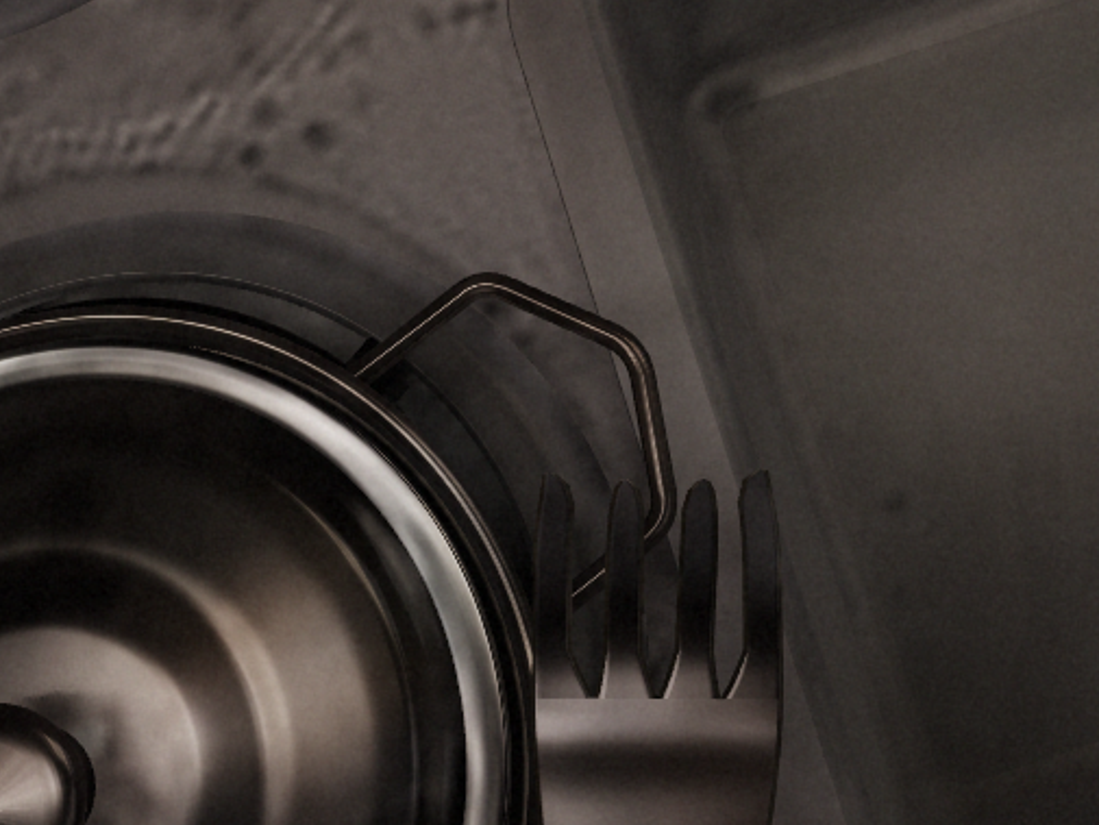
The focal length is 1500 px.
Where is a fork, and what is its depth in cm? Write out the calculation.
Position in the image: (675, 752)
Edge pixels: (531, 687), (782, 687)
Size in pixels = 782 - 531 = 251 px
True size: about 2.3 cm
Depth = focal length * true size / size in pixels = 1500 * 2.3 / 251 = 13.7 cm
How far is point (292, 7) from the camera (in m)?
0.226
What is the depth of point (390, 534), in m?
0.159
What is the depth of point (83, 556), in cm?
15.3
